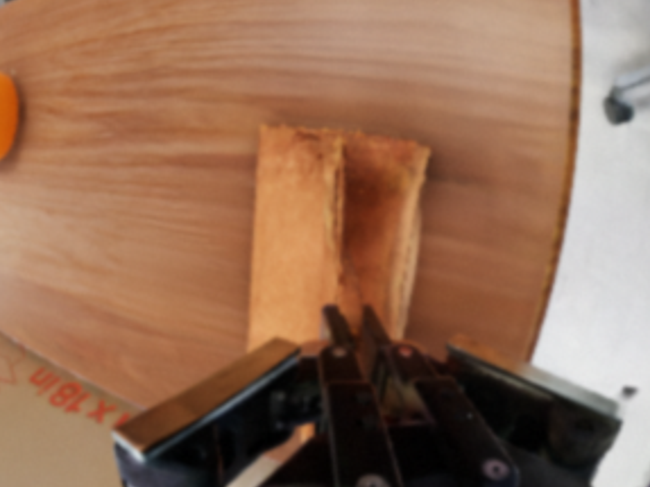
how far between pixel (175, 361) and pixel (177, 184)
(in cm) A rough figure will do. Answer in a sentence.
Measured in 3D, the distance from pixel (175, 361) to pixel (177, 184) is 12 cm.
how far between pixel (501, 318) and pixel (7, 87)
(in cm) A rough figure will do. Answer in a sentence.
Measured in 3D, the distance from pixel (501, 318) to pixel (7, 87) is 39 cm.
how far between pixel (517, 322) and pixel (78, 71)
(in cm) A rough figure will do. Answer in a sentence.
Measured in 3D, the distance from pixel (517, 322) to pixel (78, 71) is 32 cm.
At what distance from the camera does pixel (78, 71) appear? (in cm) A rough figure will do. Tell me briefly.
The scene depth at pixel (78, 71) is 24 cm.
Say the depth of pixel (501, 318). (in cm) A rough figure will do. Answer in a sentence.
Relative to the camera, pixel (501, 318) sits at a depth of 19 cm.
